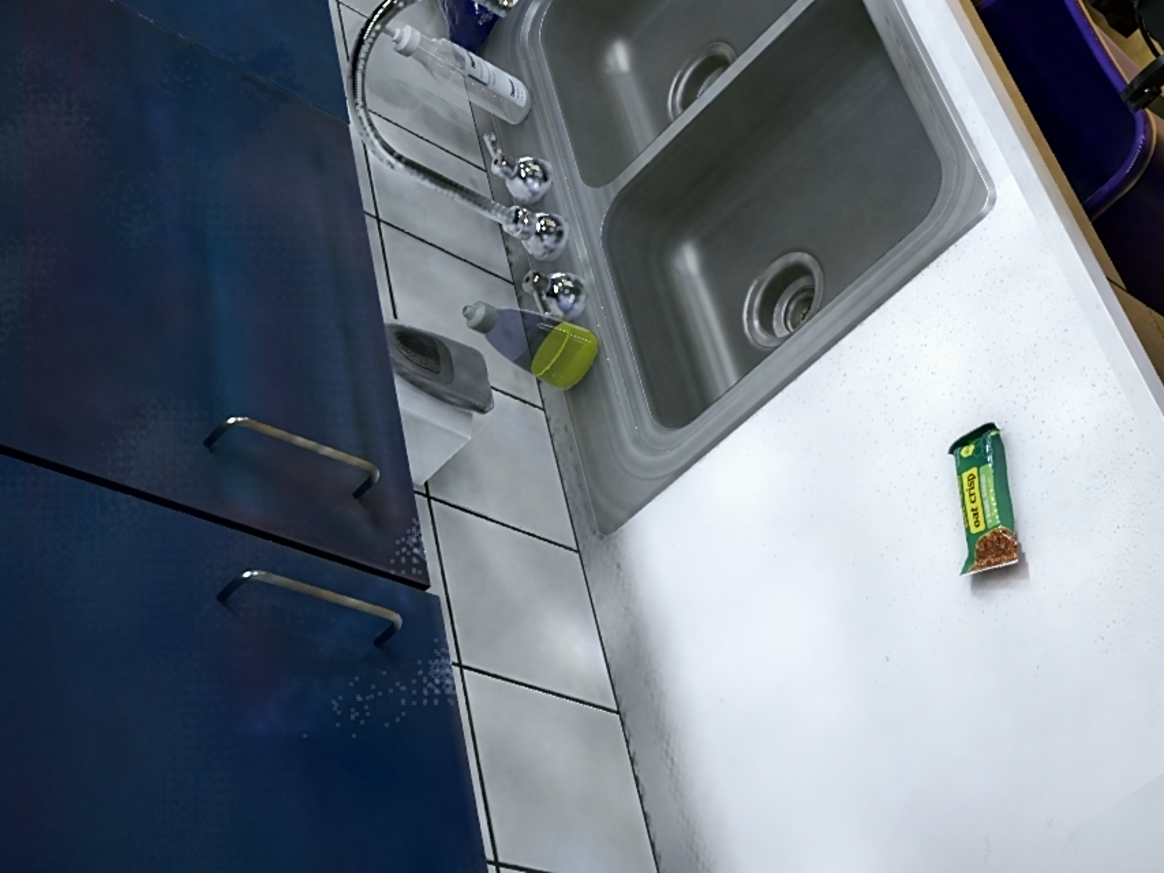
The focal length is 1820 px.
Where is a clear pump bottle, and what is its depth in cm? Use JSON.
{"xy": [498, 92], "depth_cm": 223.5}
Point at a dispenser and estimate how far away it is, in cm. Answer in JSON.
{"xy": [429, 358], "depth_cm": 174.0}
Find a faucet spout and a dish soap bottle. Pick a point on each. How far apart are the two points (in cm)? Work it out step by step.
Faucet spout: at (355, 59), depth ≈ 192.2 cm
Dish soap bottle: at (575, 352), depth ≈ 198.8 cm
Offset across the image ≈ 38.1 cm
Depth offset = 198.8 − 192.2 = 6.6 cm
Total distance = √(offset across the image² + depth offset²) = √(38.1² + 6.6²) = 38.7 cm
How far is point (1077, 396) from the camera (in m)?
1.53
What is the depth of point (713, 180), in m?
2.10
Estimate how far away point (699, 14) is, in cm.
231.3
